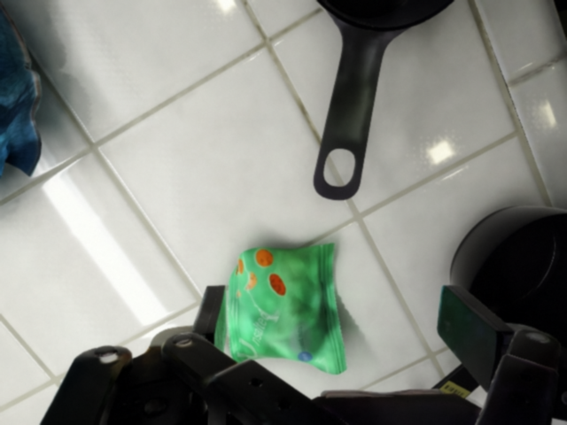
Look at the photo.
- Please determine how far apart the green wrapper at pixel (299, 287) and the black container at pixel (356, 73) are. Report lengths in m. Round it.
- Looks like 0.12 metres.
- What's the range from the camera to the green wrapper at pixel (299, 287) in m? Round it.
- About 0.24 metres.
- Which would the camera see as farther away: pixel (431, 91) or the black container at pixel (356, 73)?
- pixel (431, 91)
